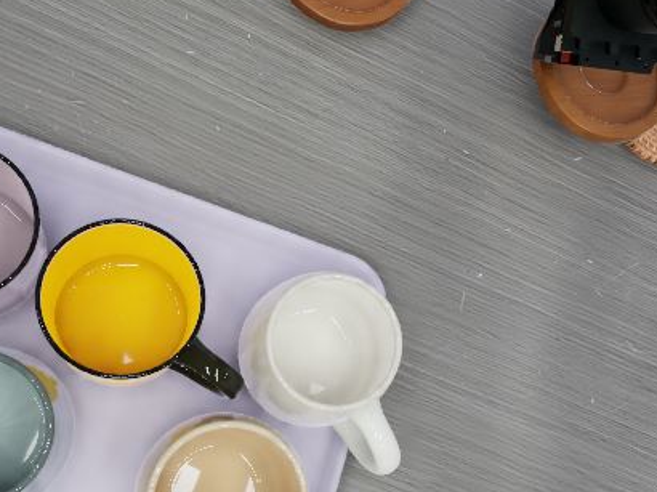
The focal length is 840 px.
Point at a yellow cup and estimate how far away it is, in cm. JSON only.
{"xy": [135, 319], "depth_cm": 52.3}
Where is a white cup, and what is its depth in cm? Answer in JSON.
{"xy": [340, 346], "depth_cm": 56.0}
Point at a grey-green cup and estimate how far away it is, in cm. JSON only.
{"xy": [21, 419], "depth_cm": 49.6}
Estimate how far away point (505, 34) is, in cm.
64.4
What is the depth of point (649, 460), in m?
0.627
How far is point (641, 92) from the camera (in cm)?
60.8
